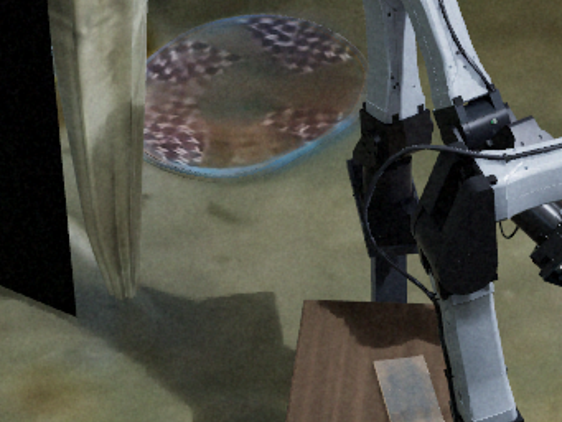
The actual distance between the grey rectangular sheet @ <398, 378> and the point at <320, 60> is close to 1.21 meters.
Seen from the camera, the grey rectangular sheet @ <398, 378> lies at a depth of 3.19 meters.
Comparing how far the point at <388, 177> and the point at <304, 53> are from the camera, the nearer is the point at <388, 177>.
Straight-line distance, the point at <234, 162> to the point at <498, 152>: 1.48 meters.
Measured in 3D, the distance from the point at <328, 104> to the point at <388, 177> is 0.90 meters.
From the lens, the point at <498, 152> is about 2.60 meters away.
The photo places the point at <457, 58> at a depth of 3.07 meters.
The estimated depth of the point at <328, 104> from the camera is 4.19 meters.
